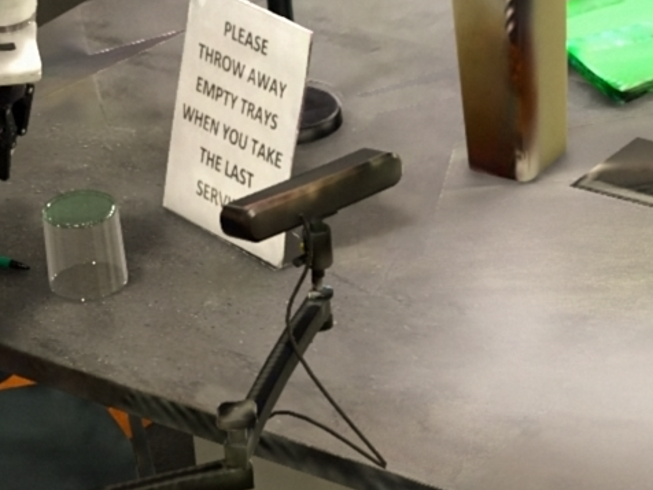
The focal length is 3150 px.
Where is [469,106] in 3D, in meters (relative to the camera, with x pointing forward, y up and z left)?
(3.389, 0.149, -0.155)

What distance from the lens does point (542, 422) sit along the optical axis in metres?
2.975

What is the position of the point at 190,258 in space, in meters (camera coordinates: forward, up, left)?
(3.309, -0.014, 0.143)

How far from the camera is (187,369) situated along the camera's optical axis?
3109mm

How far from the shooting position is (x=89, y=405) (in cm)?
370.2

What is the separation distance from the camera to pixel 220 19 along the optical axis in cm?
330.3

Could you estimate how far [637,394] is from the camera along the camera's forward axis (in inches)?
118.34

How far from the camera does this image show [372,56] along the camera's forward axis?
3.712 metres

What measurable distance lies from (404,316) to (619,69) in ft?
1.863

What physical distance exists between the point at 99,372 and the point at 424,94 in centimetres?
67.2

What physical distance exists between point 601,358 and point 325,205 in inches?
21.25

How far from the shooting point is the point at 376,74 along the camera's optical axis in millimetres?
3668

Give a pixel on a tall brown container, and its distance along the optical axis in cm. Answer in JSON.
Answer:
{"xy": [506, 21], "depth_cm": 330.4}

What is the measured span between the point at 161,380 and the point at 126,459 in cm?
59.1

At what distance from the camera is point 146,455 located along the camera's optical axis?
14.429ft
